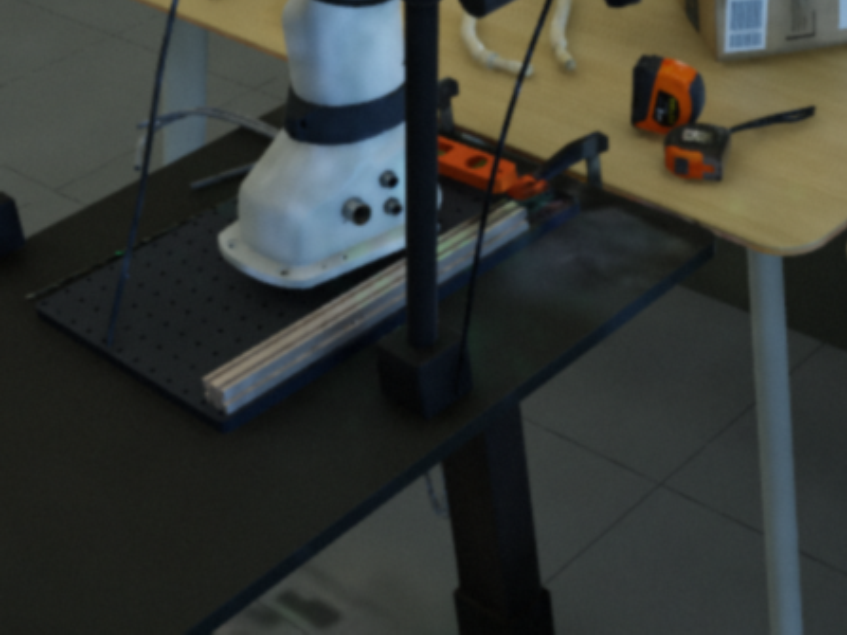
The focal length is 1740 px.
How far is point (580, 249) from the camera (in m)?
1.706
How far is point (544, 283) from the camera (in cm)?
165.8
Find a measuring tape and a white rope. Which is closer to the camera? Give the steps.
Measuring tape: at (662, 88), depth: about 191.4 cm
White rope: at (558, 35), depth: about 215.6 cm
Comparison: 191.4 < 215.6
Closer to the camera: measuring tape
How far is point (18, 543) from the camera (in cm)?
138.7
